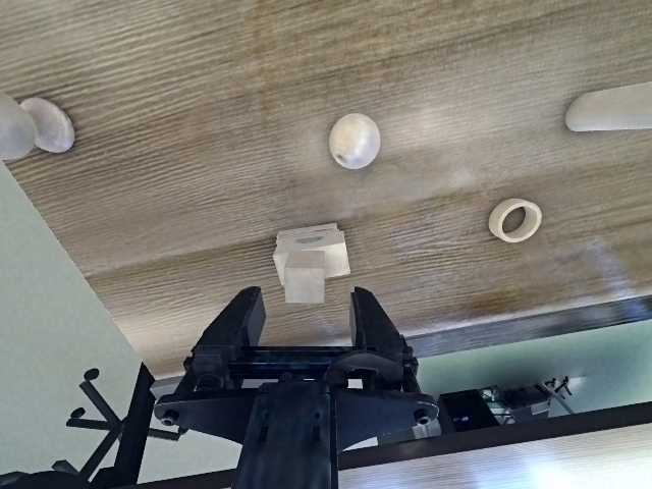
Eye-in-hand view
Prompt: How far are the wooden cylinder at (606, 103) and the goblet at (40, 128) from each other? (Unit: m) No need to be exact. Return JSON.
Response: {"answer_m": 0.45}

Prompt: Work out how far the cube at (307, 267) is from the camera's viewpoint. (Unit: m) No need to be exact. Return JSON.
Response: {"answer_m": 0.18}

Prompt: Guess how far the ring at (535, 214) is from the lens. (Unit: m) No need to be exact. Return JSON.
Response: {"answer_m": 0.24}

